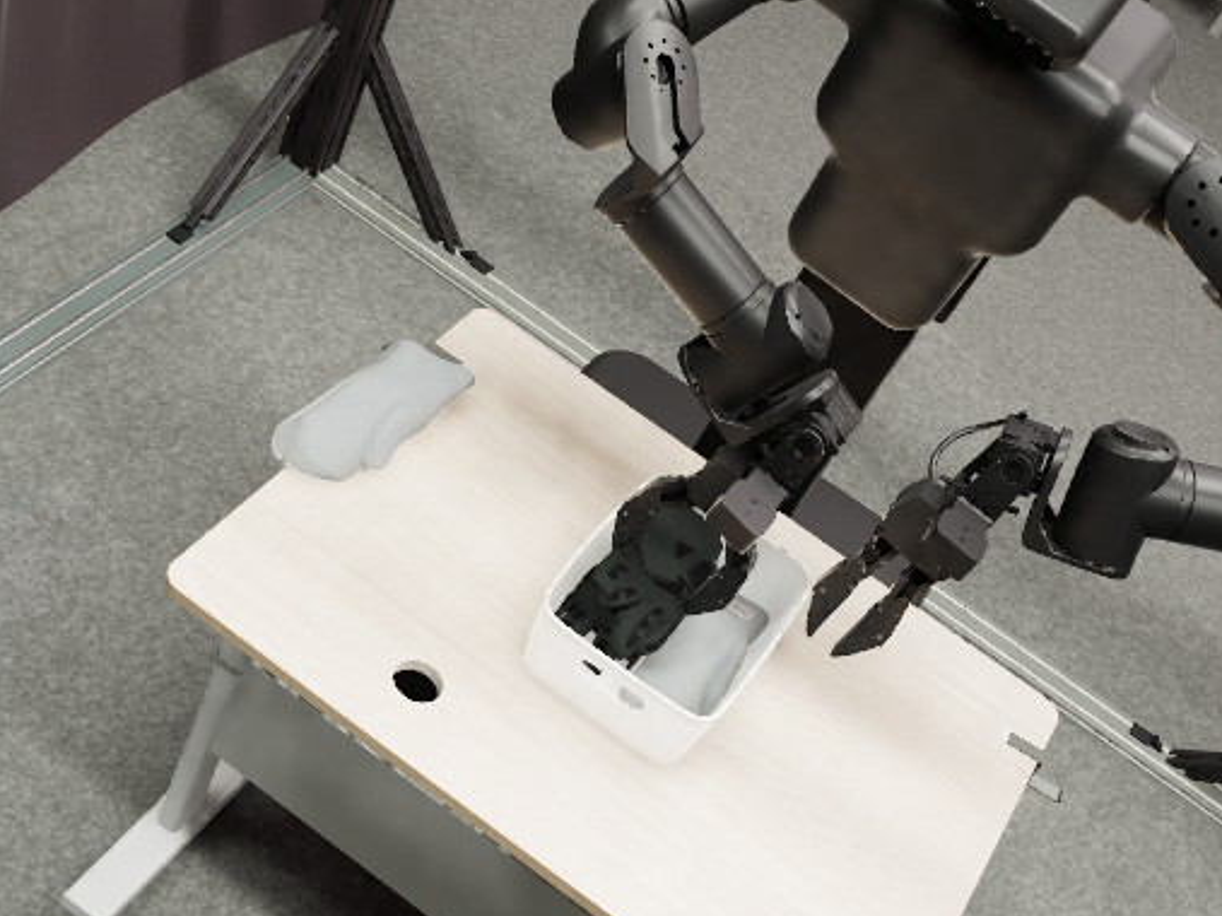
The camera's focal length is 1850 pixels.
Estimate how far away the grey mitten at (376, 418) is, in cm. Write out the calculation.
Actual size: about 9.5 cm
Opposite edges: (347, 376), (399, 450)
Apparent size = sqrt((399 - 347)^2 + (450 - 376)^2) = 90 px
Depth = focal length * actual size / apparent size = 1850 * 9.5 / 90 = 195.3 cm
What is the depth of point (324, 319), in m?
2.976
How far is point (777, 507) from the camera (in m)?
1.652
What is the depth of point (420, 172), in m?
3.107
